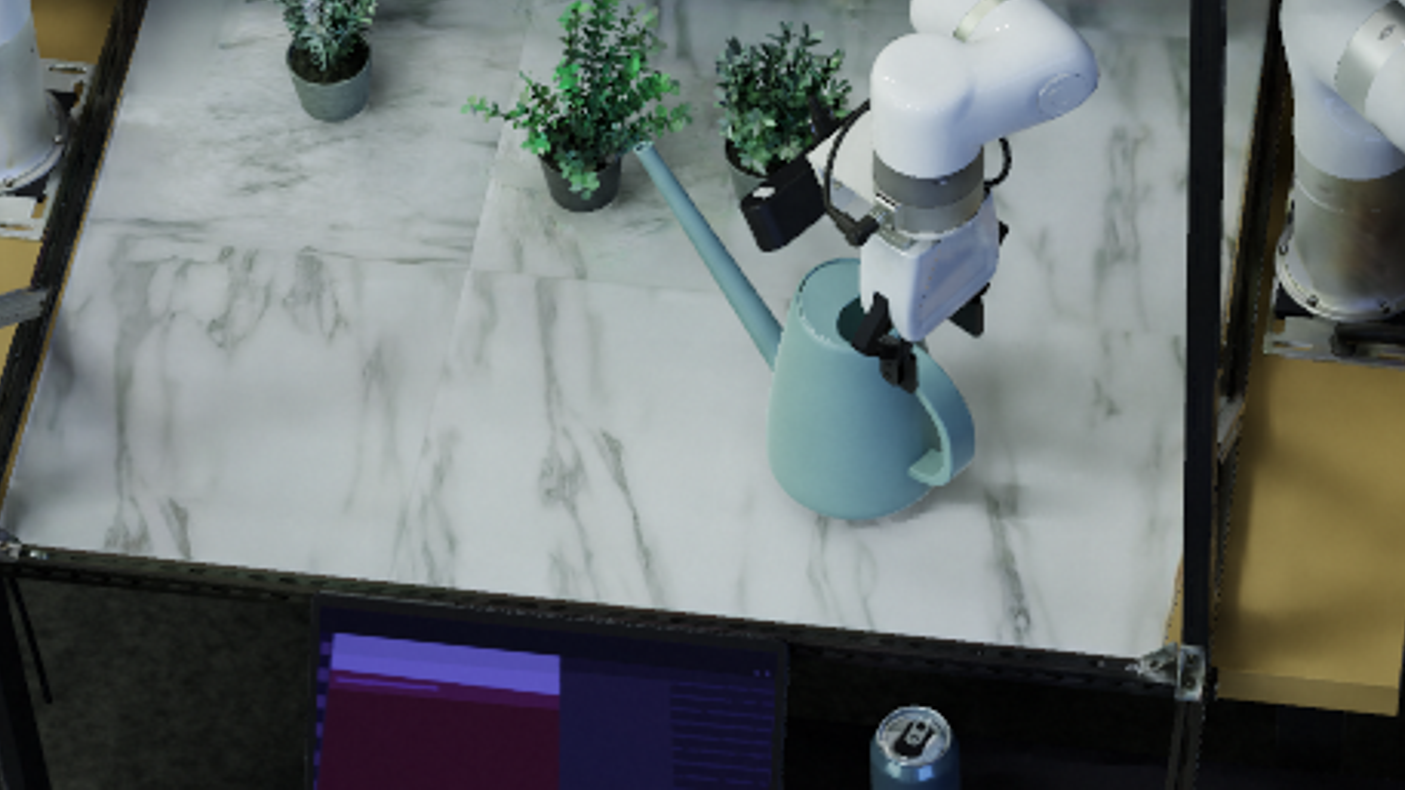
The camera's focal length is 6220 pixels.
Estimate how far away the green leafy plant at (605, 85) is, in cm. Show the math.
True span ≈ 13.1 cm
Edge pixels: (537, 153), (656, 36)
Apparent span = √((656 - 537)² + (153 - 36)²) = 167 px
Depth = focal length · true span / apparent span = 6220 · 13.1 / 167 = 487.9 cm
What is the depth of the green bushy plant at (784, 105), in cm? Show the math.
True span ≈ 10.7 cm
Edge pixels: (719, 122), (852, 89)
Apparent span = √((852 - 719)² + (122 - 89)²) = 137 px
Depth = focal length · true span / apparent span = 6220 · 10.7 / 137 = 485.8 cm
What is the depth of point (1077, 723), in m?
5.455
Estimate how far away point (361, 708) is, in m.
4.635
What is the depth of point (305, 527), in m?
4.665
